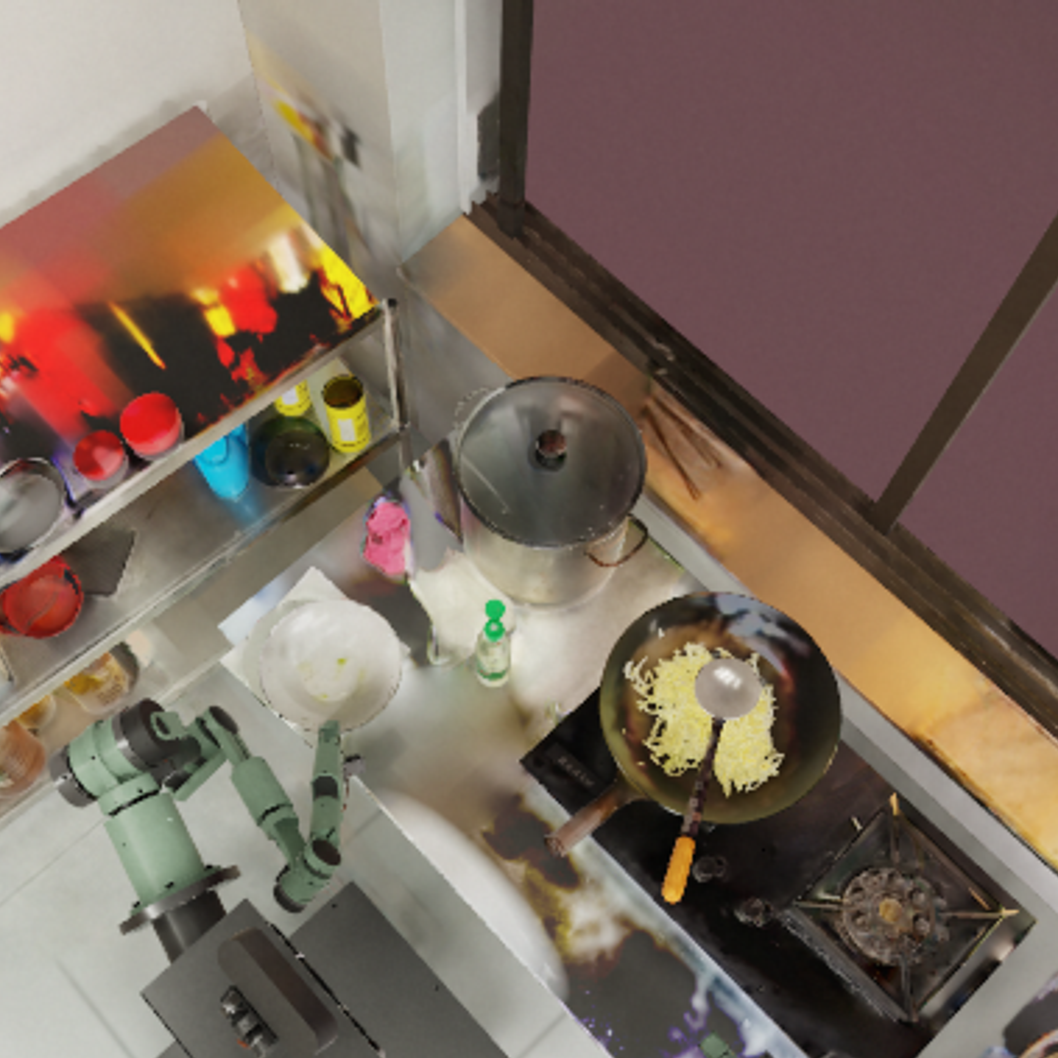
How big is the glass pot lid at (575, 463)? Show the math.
Real size ≈ 31.6 cm
Edges: (452, 463), (647, 463)
Size in pixels = 647 − 452 = 195 px
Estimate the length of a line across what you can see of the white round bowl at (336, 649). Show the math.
Real size ≈ 24.3 cm
Edges: (259, 667), (401, 667)
Size in pixels = 401 − 259 = 142 px
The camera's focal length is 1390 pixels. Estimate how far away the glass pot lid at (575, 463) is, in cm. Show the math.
Distance = focal length × real size / size in pixels = 1390 × 31.6 / 195 = 225.3 cm
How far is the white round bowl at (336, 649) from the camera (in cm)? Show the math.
Distance = focal length × real size / size in pixels = 1390 × 24.3 / 142 = 237.9 cm
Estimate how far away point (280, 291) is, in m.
2.459
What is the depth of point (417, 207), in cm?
274.5
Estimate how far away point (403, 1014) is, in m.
2.648
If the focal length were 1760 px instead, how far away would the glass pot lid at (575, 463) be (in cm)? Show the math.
Distance = focal length × real size / size in pixels = 1760 × 31.6 / 195 = 285.2 cm
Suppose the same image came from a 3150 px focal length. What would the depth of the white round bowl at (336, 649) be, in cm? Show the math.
Distance = focal length × real size / size in pixels = 3150 × 24.3 / 142 = 539.0 cm
